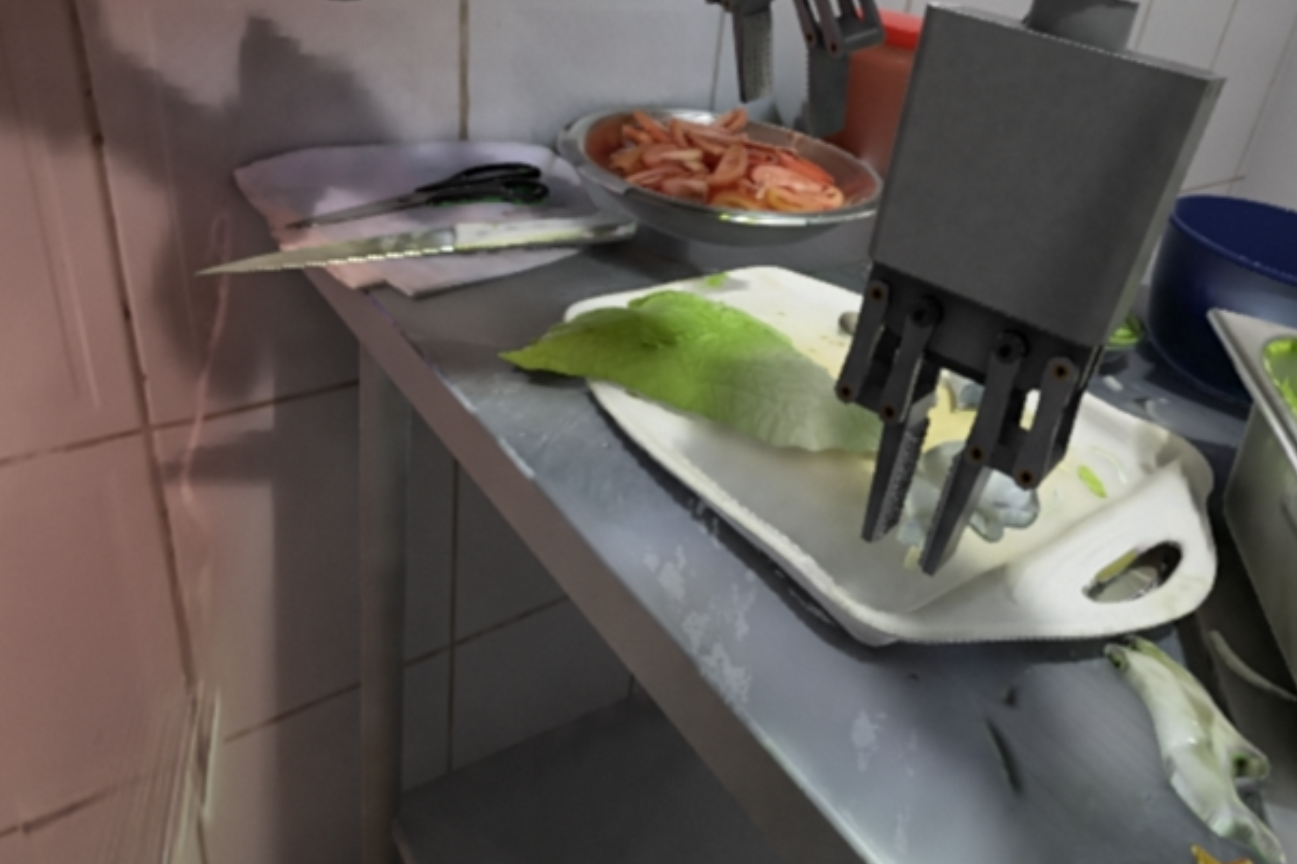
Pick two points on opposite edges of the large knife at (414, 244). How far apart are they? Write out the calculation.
True size ≈ 26.7 cm
Opposite edges: (220, 265), (635, 222)
Size in pixels = sqrt((635 - 220)^2 + (265 - 222)^2) = 417 px
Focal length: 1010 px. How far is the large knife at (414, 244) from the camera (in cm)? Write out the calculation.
Distance from the camera = focal length * true size / size in pixels = 1010 * 26.7 / 417 = 64.7 cm
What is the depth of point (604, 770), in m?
1.129
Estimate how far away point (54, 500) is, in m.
0.733
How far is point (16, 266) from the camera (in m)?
0.651
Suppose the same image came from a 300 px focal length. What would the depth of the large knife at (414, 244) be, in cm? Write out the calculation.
Distance from the camera = focal length * true size / size in pixels = 300 * 26.7 / 417 = 19.2 cm
